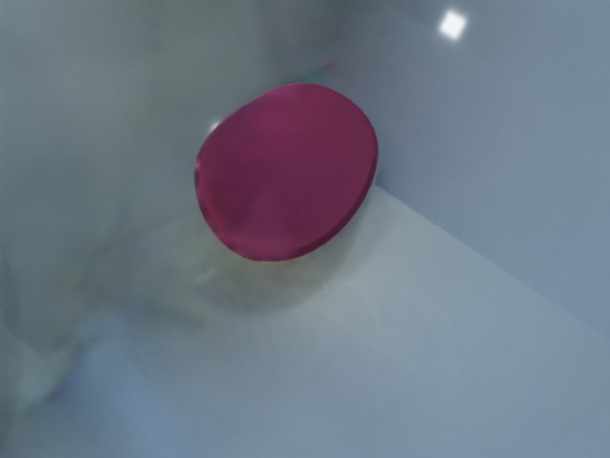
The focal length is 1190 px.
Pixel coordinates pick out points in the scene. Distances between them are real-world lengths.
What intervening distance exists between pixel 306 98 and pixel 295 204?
14.1 centimetres

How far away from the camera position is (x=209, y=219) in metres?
1.36

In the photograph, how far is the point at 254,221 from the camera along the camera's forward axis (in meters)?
1.36

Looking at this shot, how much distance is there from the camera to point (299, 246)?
4.431 feet

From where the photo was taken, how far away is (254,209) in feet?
4.48

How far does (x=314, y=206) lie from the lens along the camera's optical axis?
1372 mm

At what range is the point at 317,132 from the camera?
4.635 feet

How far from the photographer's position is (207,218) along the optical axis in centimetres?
136.1

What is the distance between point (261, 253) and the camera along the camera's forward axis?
52.92 inches

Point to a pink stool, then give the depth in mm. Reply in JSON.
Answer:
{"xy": [309, 174], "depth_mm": 1389}

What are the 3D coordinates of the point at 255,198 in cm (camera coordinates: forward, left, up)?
(137.1, 5.6, 3.5)

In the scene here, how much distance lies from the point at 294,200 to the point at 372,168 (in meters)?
0.10

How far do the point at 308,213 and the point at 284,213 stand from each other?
0.03 metres

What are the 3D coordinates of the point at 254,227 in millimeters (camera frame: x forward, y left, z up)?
(1356, 58, 2)

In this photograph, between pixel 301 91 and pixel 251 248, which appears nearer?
pixel 251 248

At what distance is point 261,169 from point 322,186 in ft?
0.24
